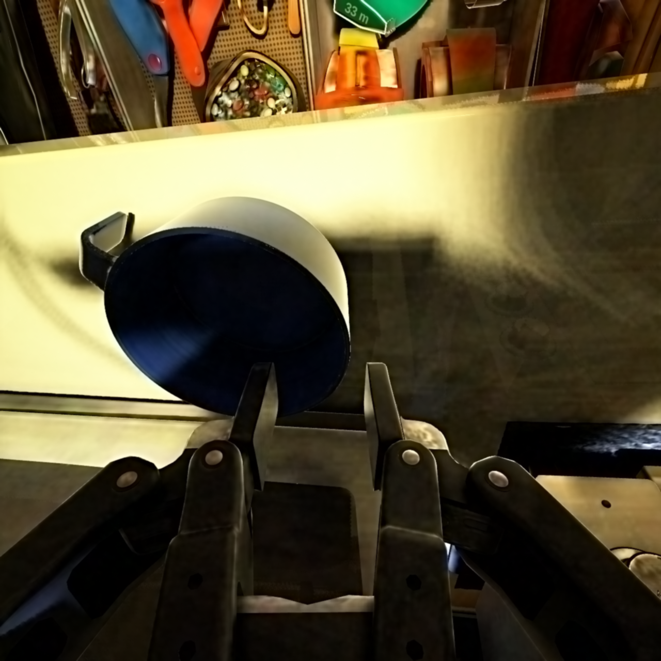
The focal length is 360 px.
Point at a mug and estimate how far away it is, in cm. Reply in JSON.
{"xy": [214, 324], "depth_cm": 21.5}
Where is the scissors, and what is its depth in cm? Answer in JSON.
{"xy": [148, 23], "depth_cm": 27.0}
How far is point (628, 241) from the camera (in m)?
0.162
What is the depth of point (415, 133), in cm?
14.4
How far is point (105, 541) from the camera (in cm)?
8.7
